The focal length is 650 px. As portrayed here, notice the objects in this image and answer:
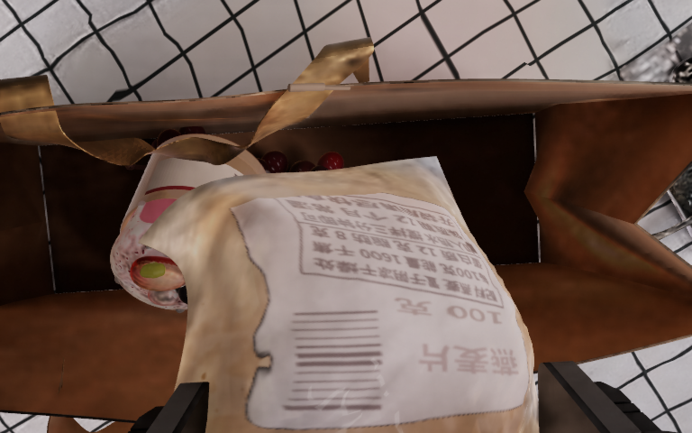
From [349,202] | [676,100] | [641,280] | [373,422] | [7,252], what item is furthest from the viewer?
[7,252]

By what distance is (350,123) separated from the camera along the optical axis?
49.6 centimetres

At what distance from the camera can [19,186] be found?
45.6 cm

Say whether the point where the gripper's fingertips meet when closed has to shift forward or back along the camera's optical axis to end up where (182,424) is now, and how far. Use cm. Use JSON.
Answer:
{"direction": "back", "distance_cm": 2.6}

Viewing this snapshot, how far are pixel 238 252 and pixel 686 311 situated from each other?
0.204 metres

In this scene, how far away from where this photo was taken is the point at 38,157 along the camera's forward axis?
0.514 metres

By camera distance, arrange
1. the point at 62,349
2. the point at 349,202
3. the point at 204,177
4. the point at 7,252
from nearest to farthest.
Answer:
the point at 349,202, the point at 62,349, the point at 204,177, the point at 7,252

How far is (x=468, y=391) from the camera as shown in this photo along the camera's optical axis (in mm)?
116

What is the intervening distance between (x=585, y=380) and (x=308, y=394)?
0.182 feet

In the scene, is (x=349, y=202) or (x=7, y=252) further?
(x=7, y=252)

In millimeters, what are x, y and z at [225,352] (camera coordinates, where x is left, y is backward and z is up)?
(26, -140, -29)

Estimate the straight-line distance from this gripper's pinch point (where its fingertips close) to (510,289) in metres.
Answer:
0.256

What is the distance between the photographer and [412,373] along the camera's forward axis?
116 mm

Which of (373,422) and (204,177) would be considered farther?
(204,177)

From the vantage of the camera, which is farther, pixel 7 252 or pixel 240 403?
pixel 7 252

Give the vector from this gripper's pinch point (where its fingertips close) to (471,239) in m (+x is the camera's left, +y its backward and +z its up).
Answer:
(-0.024, -0.015, 0.038)

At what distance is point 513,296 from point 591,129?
10.4cm

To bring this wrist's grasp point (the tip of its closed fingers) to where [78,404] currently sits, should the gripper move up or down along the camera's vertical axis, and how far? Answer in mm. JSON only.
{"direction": "down", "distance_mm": 29}

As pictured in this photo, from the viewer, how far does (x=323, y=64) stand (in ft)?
0.752

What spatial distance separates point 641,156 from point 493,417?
0.666ft

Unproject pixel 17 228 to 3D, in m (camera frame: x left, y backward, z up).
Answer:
(0.215, -0.424, -0.008)

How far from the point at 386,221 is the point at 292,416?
0.165 feet

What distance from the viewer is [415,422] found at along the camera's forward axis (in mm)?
112

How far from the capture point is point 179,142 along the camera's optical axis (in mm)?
330

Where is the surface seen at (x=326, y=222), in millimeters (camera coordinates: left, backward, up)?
(4, -148, -1)

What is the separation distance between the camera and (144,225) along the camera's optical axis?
1.154 feet

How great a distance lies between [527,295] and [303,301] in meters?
0.259
